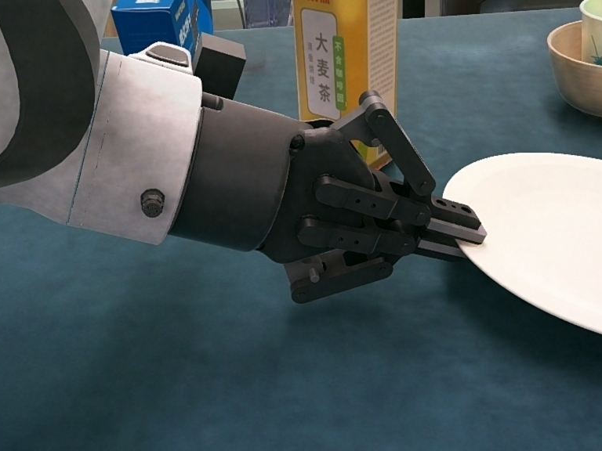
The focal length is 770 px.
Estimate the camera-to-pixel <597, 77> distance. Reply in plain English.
Close to 23.3 in.

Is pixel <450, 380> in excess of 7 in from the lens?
yes

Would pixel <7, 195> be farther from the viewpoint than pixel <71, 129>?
yes

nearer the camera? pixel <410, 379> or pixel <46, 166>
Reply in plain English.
Pixel <46, 166> is closer to the camera.

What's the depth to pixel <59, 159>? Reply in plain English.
10.3 in, roughly.

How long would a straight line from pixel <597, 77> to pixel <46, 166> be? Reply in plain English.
18.3 in

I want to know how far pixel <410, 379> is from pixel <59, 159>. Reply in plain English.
The distance is about 8.8 in.

